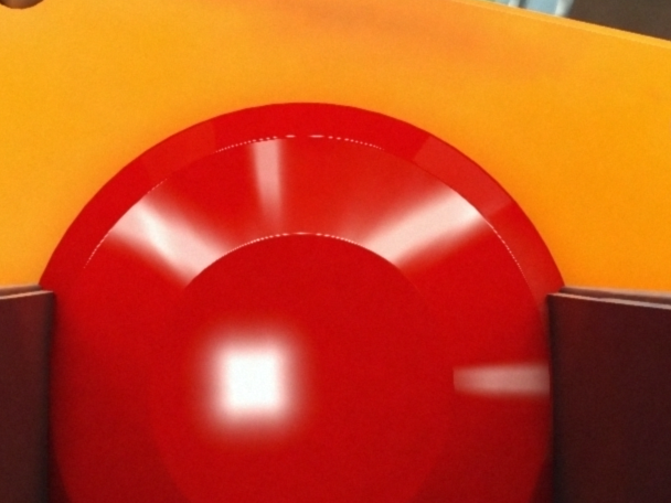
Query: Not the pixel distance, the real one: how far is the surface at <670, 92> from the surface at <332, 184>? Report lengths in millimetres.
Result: Approximately 41 millimetres.
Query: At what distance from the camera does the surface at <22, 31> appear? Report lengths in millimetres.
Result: Roughly 100 millimetres.
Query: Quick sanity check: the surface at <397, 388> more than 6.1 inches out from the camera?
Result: Nope
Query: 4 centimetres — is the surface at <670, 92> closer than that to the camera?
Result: Nope
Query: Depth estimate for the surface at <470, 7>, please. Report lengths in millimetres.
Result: The surface at <470, 7> sits about 102 millimetres away.
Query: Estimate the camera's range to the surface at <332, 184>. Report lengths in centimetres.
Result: The surface at <332, 184> sits about 7.7 centimetres away.
